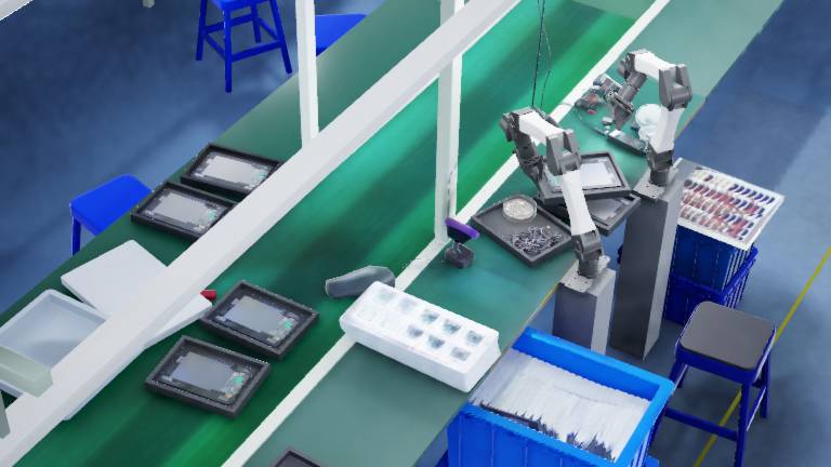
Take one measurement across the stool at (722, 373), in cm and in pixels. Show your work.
Actual size: about 42.4 cm
Edge pixels: (707, 432), (740, 311)
Apparent size = sqrt((740 - 707)^2 + (432 - 311)^2) = 125 px
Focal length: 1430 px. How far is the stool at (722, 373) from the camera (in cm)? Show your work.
Distance = focal length * actual size / apparent size = 1430 * 42.4 / 125 = 485.1 cm
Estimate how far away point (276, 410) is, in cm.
406.2
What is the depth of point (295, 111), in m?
5.224
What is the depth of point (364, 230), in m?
4.706
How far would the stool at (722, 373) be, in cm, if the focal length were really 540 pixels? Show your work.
Distance = focal length * actual size / apparent size = 540 * 42.4 / 125 = 183.2 cm
